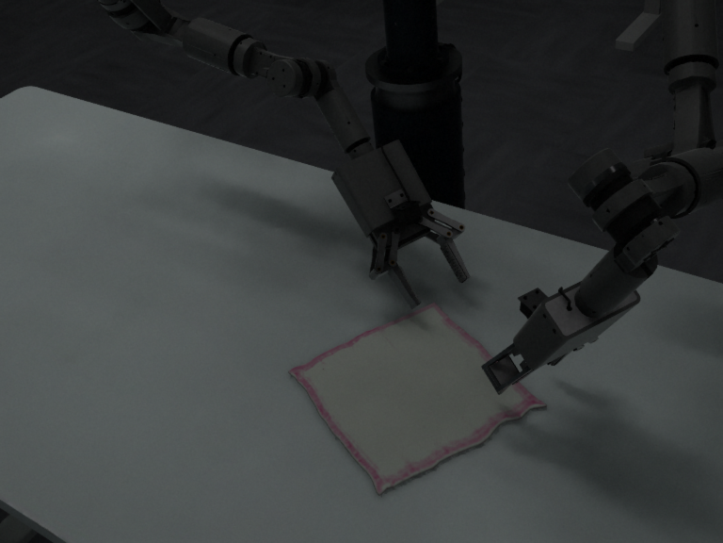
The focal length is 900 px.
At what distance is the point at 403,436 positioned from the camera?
1017 mm

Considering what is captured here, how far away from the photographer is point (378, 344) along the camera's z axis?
113.9 cm

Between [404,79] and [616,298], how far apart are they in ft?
2.45

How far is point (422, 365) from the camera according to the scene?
1.10 m

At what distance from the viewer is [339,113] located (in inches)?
46.03

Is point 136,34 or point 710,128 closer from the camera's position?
point 710,128

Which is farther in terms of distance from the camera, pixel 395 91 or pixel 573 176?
pixel 395 91

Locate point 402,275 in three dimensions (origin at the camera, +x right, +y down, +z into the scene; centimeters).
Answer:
(5.2, 0.5, 113.6)

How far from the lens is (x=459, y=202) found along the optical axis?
1621mm

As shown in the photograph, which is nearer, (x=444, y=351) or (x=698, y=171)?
(x=698, y=171)

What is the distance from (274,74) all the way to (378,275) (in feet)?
0.94

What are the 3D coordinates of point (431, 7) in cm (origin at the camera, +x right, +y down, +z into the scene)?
(11.0, -41.5, 140.8)

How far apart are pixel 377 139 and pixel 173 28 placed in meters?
0.43

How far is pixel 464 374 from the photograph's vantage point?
1083 mm

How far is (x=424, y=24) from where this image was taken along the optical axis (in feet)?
4.64

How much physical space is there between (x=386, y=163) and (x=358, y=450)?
1.230 feet

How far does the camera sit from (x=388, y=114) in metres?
1.49

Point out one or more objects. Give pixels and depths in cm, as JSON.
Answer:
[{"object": "white dish cloth", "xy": [421, 411], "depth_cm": 104.4}]
